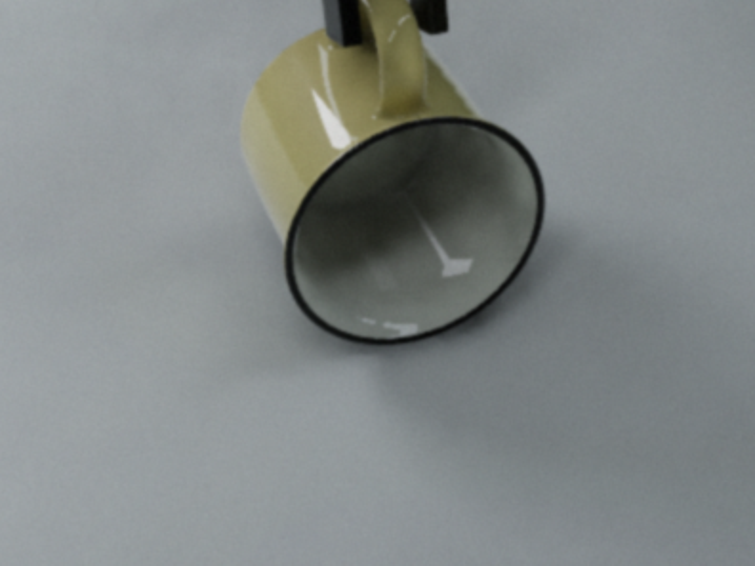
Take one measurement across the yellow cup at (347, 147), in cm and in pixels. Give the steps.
Real size ≈ 12.0 cm
Opposite edges: (275, 57), (480, 312)
Apparent size = √((480 - 275)² + (312 - 57)²) = 327 px
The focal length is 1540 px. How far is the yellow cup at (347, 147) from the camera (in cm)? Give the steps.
Distance = focal length · real size / apparent size = 1540 · 12.0 / 327 = 56.5 cm
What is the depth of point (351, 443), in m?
0.526
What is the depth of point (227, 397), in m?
0.544
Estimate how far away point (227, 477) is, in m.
0.514
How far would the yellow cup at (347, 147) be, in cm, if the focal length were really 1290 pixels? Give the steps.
Distance = focal length · real size / apparent size = 1290 · 12.0 / 327 = 47.3 cm
